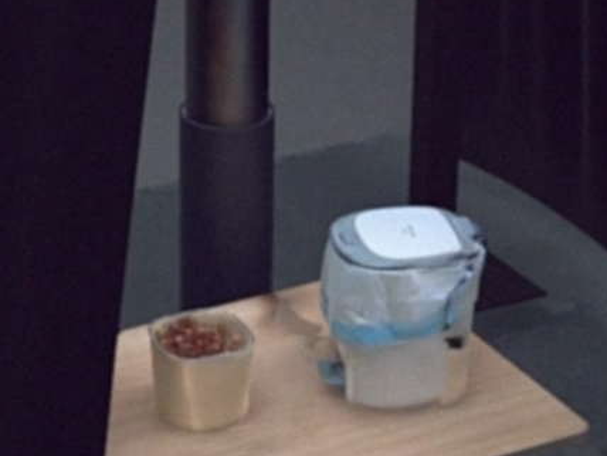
Taking depth into account, the container at (233, 328) and the cream bucket at (227, 385) are 0.11 m apart.
Pixel (322, 296) is at a depth of 4.52 m.
Looking through the camera, the cream bucket at (227, 385) is about 4.38 m away.
Pixel (200, 392) lies at roughly 4.37 m from the camera.
